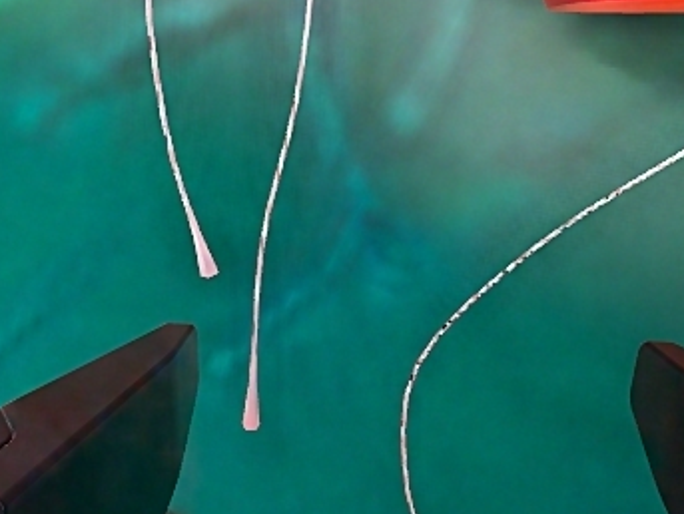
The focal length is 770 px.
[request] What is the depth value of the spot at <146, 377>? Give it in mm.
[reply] Around 86 millimeters.
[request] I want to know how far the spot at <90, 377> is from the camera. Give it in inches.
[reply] Around 3.3 inches.
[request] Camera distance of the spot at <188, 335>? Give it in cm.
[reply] Around 10.3 centimeters.
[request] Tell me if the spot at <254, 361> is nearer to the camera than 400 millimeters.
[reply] Yep.
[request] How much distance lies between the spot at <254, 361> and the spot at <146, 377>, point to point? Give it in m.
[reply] Around 0.082 meters.
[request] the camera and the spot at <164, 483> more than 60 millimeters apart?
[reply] Yep.
